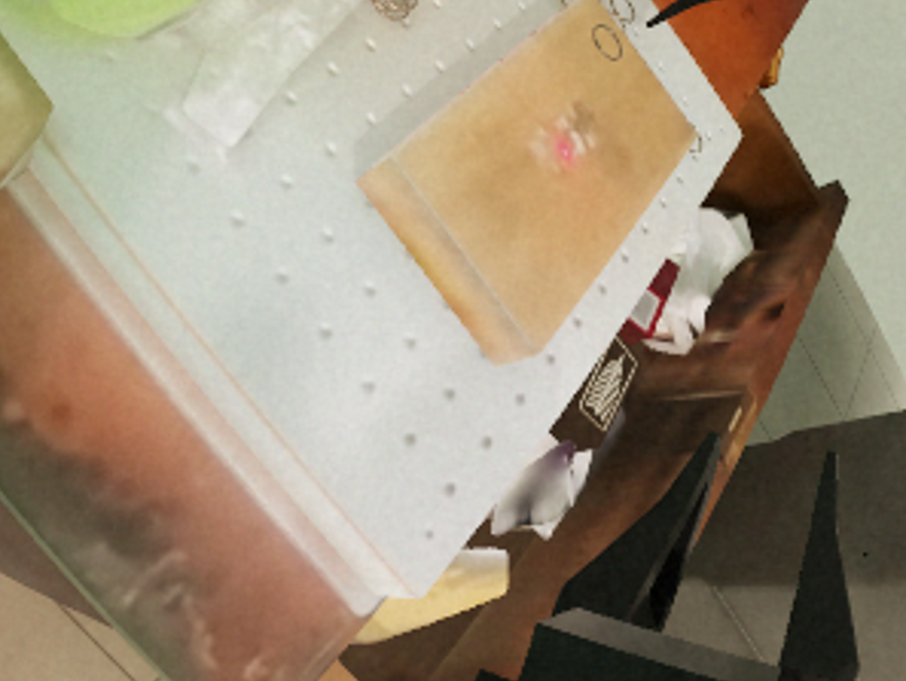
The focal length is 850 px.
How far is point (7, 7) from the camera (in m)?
0.268
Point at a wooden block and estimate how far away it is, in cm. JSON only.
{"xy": [559, 172], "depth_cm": 34.4}
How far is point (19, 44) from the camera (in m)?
0.268
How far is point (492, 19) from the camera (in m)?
0.388
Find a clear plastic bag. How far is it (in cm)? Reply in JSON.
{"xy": [224, 108], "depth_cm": 29.6}
